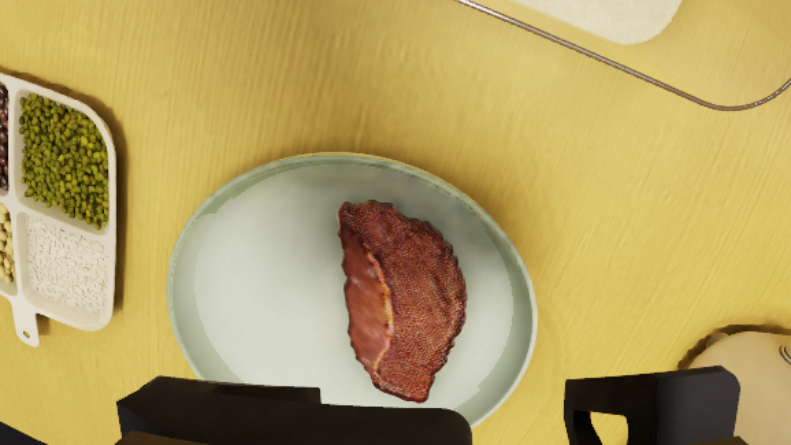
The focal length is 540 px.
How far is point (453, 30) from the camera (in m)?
0.257
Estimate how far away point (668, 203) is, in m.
0.297
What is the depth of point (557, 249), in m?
0.304
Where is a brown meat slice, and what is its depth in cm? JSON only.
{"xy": [423, 274], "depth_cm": 28.5}
